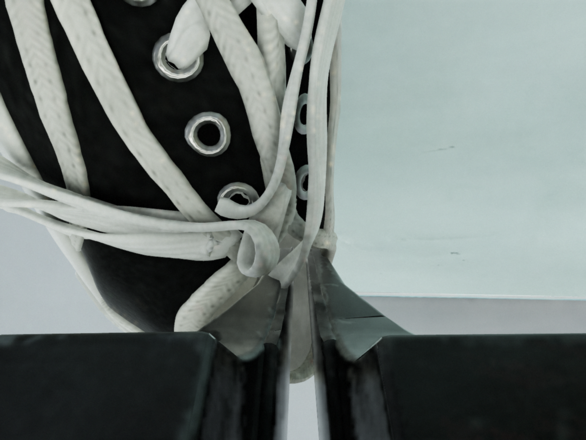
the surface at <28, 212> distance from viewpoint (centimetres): 10.8
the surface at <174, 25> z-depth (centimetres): 8.3
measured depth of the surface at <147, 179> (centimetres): 9.4
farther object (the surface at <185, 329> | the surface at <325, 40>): surface at <185, 329>
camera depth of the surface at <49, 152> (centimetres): 9.4
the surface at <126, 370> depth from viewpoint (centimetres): 3.4
